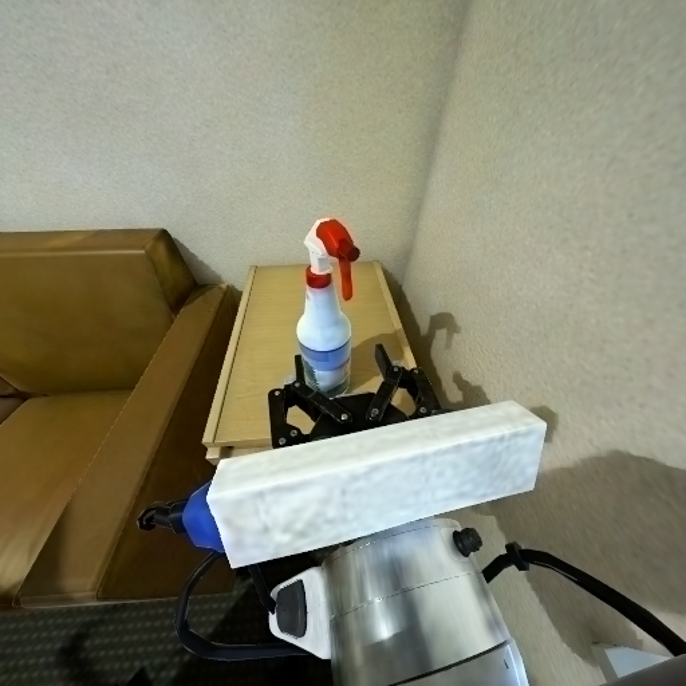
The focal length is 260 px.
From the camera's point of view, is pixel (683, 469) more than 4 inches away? yes
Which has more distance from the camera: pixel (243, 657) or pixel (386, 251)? pixel (386, 251)
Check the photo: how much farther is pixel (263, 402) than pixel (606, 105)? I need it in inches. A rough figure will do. 9 inches
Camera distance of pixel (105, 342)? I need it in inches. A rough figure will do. 27 inches
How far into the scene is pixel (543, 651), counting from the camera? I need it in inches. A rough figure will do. 13 inches
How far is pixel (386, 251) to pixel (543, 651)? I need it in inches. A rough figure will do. 32 inches
